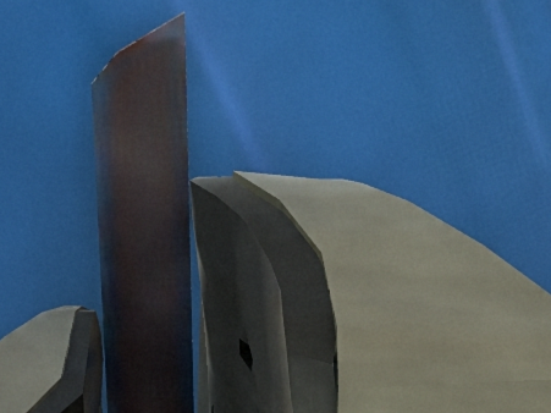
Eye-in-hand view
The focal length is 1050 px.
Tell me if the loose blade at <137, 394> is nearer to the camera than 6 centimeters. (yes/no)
No
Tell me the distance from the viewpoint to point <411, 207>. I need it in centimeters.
About 7.0 centimeters.
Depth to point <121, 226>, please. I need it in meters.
That's 0.095 meters.
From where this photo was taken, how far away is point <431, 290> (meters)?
Roughly 0.061 meters from the viewpoint.
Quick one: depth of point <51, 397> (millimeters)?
Roughly 80 millimeters from the viewpoint.
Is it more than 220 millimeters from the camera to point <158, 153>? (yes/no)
No
